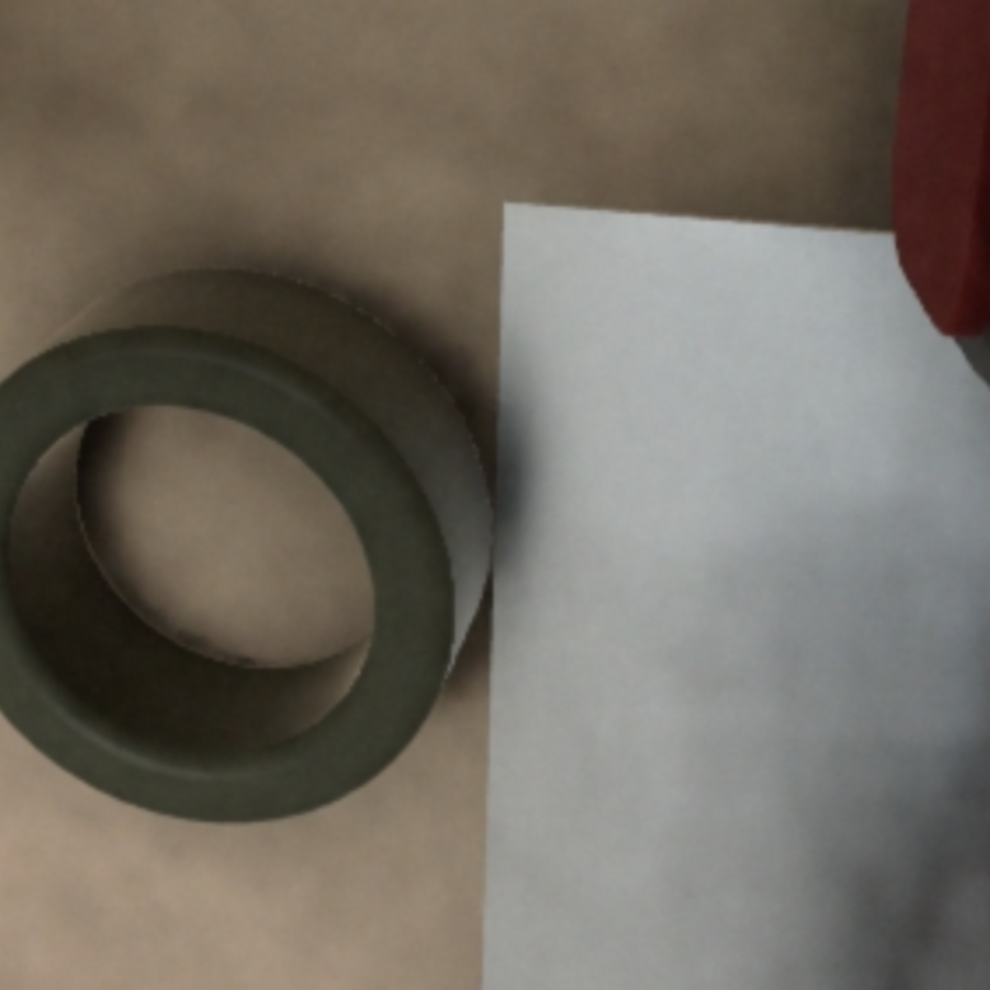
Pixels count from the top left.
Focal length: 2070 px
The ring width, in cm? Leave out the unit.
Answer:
6
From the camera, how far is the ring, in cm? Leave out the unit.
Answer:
19
